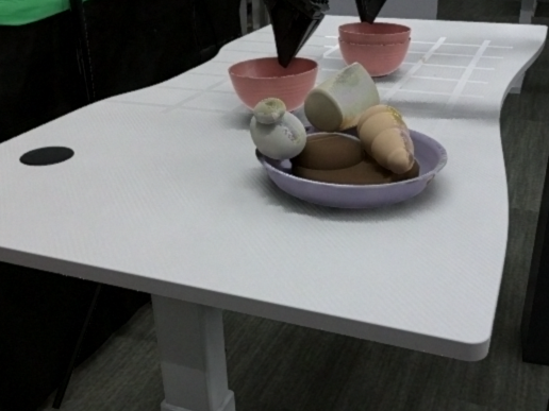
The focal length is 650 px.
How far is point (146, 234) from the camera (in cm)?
57.1
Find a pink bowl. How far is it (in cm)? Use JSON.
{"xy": [381, 58], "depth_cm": 99.9}
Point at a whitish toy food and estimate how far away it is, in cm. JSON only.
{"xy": [279, 137], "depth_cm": 61.8}
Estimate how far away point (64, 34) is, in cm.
126.1
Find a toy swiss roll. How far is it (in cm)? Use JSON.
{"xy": [355, 87], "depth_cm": 69.4}
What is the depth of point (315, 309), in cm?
46.3
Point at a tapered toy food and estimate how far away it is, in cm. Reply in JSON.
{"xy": [394, 142], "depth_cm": 61.2}
